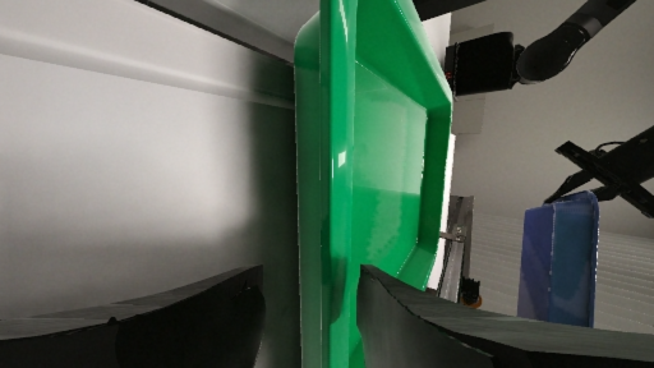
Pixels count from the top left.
Distance of the surface at (316,343) relative to the surface at (304,193)? Use inches. Just the number.

2.8

Guess how far the surface at (316,343) is from the lens. Use inches. Just the number.

3.8

Is the surface at (205,14) further away from the camera than the surface at (428,67)?

no

I want to know how far the surface at (288,323) is from the surface at (205,14). Use inches. Just the number.

5.2

how far away is the surface at (210,93) from the surface at (266,207)
Use inches. Just the number.

1.7

Relative to the camera, is the surface at (288,323) nearer than the surface at (210,93)?

no

How much distance separates the camera from the surface at (304,193)? Use inches. Just the number.

3.5

